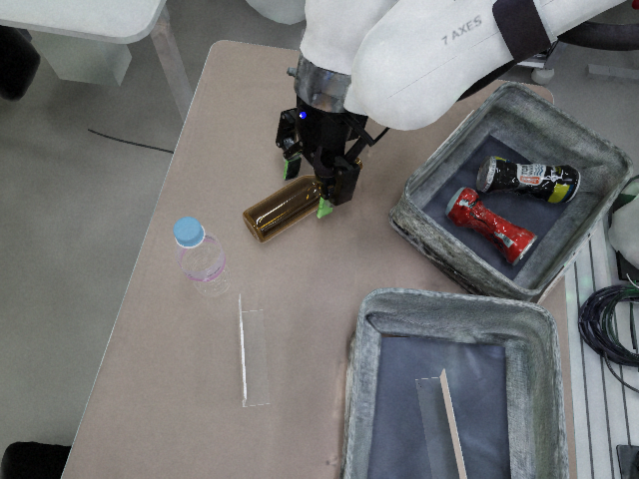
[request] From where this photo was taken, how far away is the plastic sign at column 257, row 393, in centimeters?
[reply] Its depth is about 58.7 cm.
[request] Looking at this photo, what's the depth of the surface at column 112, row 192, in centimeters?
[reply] Approximately 168.2 cm.
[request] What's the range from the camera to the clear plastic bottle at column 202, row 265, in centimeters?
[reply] 53.1 cm, roughly.
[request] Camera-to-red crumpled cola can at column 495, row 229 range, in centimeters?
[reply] Looks like 63.9 cm.
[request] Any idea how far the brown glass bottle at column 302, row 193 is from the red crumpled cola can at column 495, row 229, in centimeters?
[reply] I'd say 27.1 cm.
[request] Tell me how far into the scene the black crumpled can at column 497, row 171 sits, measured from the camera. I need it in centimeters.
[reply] It's roughly 66.6 cm from the lens.
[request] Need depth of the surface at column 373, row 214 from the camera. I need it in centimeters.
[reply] 69.9 cm from the camera.
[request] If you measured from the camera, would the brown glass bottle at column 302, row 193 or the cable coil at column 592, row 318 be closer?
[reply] I'd say the brown glass bottle.
